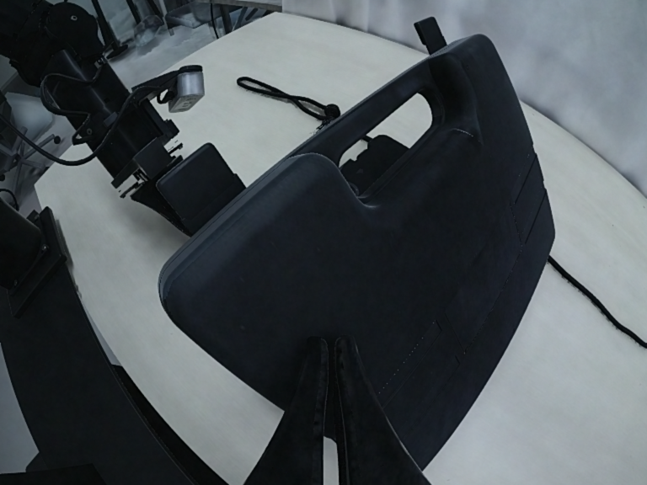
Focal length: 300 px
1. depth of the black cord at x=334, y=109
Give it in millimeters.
~380 mm.
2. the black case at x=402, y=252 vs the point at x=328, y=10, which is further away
The point at x=328, y=10.
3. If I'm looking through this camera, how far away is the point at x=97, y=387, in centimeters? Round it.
~22 cm.
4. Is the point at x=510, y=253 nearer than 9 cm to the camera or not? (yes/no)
No.
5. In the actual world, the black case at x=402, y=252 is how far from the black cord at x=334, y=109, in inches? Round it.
~12 in.
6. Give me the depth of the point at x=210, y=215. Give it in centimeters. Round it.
~11 cm.
